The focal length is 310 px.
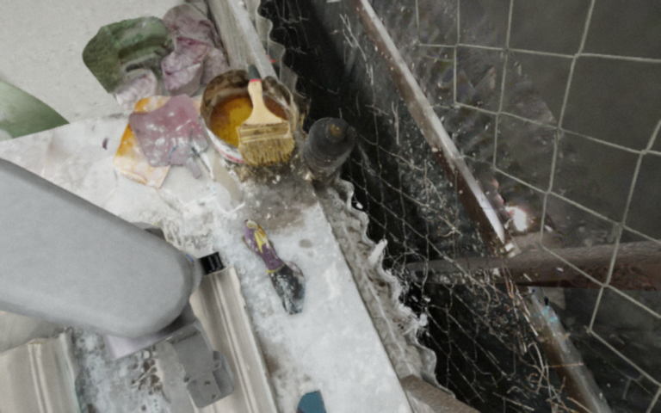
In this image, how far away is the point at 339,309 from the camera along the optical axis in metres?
0.52

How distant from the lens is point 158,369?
445 mm

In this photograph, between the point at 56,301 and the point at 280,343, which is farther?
the point at 280,343

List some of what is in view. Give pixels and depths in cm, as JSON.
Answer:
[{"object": "pink bag", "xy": [185, 70], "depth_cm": 123.7}, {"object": "green sack", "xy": [146, 40], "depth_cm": 112.7}, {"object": "mauve plastic scraper", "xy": [168, 135], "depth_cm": 54.4}, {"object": "paint brush", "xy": [270, 137], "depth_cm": 49.5}, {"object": "black grimy bottle", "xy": [319, 150], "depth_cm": 47.4}, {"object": "purple handled scraper", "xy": [286, 286], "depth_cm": 50.1}]

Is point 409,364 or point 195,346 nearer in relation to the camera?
point 195,346

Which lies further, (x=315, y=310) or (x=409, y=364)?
(x=409, y=364)

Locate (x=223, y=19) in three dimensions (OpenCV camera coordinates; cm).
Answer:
(-39.2, -68.5, 111.9)

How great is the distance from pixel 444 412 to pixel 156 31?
1429mm

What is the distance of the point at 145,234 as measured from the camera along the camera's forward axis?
200 mm

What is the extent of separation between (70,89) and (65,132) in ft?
3.38

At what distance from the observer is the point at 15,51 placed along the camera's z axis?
126.2 cm

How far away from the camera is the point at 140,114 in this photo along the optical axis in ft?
1.79

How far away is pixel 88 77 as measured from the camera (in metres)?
1.29

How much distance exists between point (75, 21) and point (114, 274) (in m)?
1.76

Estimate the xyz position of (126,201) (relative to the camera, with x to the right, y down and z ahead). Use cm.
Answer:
(-33.6, -0.8, 50.5)

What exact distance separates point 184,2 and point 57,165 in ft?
4.54

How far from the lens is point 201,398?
0.33 meters

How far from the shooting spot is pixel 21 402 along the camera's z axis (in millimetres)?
386
